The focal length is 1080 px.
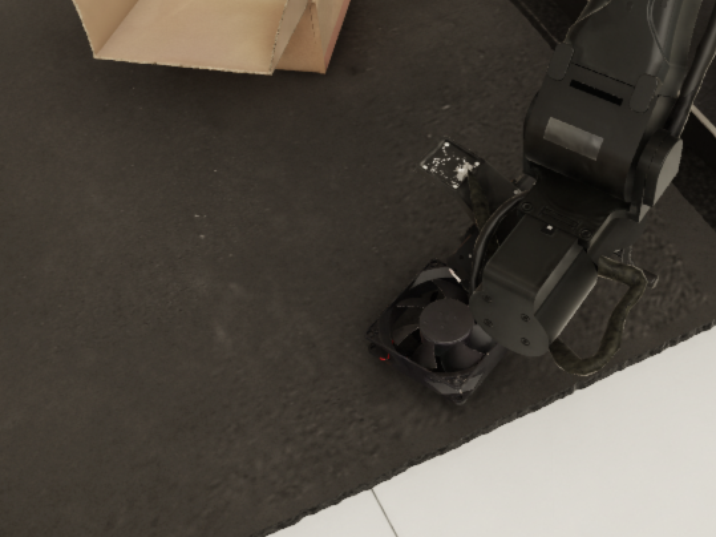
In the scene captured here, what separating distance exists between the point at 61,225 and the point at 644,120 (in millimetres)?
579

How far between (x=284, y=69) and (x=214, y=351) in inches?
13.24

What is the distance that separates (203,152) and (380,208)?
186mm

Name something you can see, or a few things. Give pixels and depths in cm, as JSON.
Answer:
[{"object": "cooling fan", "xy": [464, 339], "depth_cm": 81.6}, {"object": "open cardboard box", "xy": [231, 7], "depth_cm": 100.4}]

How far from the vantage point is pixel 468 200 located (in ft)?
2.45

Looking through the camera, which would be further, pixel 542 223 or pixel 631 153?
pixel 542 223

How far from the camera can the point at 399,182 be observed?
97.3 cm

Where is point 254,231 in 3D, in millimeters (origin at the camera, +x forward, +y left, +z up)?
(954, 91, 32)

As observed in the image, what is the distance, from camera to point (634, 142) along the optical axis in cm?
59.5

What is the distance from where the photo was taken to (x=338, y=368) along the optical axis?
2.809 ft

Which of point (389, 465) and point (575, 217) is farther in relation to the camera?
point (389, 465)

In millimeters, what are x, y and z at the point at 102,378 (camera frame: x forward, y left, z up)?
(873, 206, -89)

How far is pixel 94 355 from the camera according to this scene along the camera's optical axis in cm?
88.8

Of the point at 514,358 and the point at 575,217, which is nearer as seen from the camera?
the point at 575,217

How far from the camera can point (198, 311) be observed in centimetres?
90.6

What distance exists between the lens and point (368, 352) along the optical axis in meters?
0.86

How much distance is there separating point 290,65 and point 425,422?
424 millimetres

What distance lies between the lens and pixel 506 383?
83.2cm
